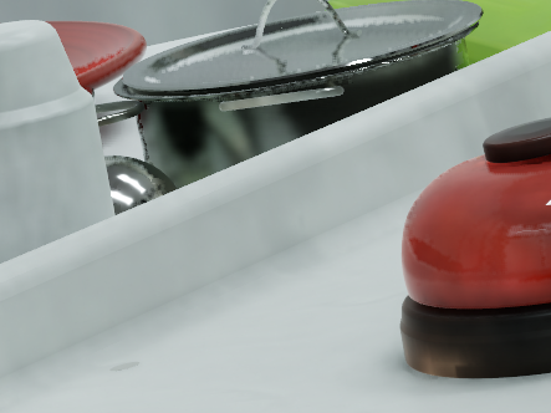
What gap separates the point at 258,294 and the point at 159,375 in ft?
0.230

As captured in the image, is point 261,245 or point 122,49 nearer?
point 261,245

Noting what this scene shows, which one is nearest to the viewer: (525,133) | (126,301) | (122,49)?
(525,133)

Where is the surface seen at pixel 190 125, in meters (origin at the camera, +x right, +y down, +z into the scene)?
(-0.022, -0.021, 1.083)

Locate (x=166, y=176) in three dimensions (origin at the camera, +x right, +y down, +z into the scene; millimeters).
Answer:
(-28, -8, 1065)

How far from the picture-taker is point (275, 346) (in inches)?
35.98

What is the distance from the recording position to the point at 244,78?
107.8 cm

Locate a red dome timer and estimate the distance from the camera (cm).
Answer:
(535, 266), 83.9 cm

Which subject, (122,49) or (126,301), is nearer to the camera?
(126,301)

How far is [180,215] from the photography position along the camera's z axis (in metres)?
0.965

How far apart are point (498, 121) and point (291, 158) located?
0.083 meters

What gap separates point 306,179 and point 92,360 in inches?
3.79

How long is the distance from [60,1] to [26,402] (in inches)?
45.61

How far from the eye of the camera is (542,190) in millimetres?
844

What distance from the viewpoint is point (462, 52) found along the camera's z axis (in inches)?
43.40

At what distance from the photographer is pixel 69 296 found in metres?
0.932

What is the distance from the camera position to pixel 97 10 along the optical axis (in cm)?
208.9

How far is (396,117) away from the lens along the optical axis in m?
1.033
